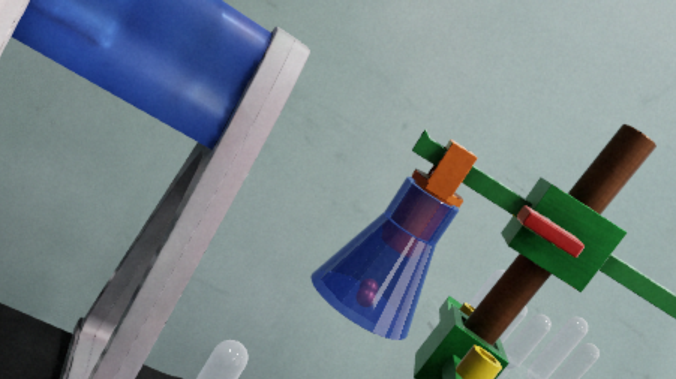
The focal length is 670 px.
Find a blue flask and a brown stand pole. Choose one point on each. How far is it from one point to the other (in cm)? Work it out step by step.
Blue flask: pixel (390, 297), depth ≈ 27.8 cm
Brown stand pole: pixel (627, 143), depth ≈ 26.3 cm
Offset in the image plane ≈ 11.1 cm
Depth offset = 27.8 − 26.3 = 1.5 cm
Straight-line distance = √(offset in the image plane² + depth offset²) = √(11.1² + 1.5²) = 11.2 cm
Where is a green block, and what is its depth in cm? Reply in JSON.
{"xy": [450, 361], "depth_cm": 27.7}
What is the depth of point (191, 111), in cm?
34.3
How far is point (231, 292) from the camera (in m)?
0.845
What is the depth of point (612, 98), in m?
0.818
